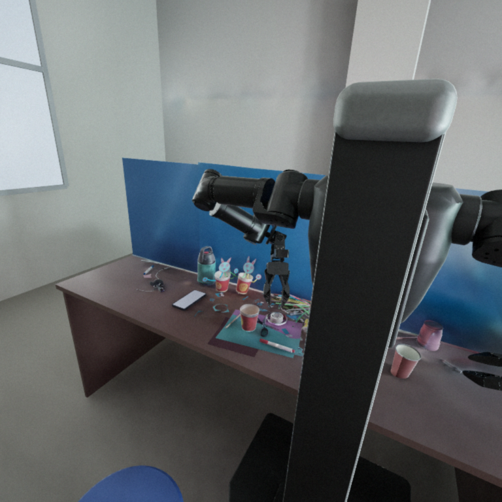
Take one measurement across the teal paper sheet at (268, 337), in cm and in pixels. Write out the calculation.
Actual size ≈ 31.2 cm
Edges: (219, 327), (299, 344)
Size in the image = √((299 - 219)² + (344 - 327)²) = 82 px
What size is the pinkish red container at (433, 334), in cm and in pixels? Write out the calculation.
Actual size ≈ 10.8 cm
Edges: (425, 349), (434, 321)
Size in the image = √((434 - 425)² + (349 - 321)²) = 29 px
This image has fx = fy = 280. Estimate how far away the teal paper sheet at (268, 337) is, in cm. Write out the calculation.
Depth = focal length × actual size / size in the image = 280 × 31.2 / 82 = 106.5 cm
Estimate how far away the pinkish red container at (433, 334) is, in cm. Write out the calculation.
Depth = focal length × actual size / size in the image = 280 × 10.8 / 29 = 104.3 cm
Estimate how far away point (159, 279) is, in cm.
142.8
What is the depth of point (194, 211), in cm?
143.5
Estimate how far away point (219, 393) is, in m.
1.710
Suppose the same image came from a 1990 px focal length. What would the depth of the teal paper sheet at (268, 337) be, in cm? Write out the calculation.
Depth = focal length × actual size / size in the image = 1990 × 31.2 / 82 = 757.2 cm
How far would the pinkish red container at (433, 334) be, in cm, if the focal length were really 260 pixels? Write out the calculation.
Depth = focal length × actual size / size in the image = 260 × 10.8 / 29 = 96.8 cm
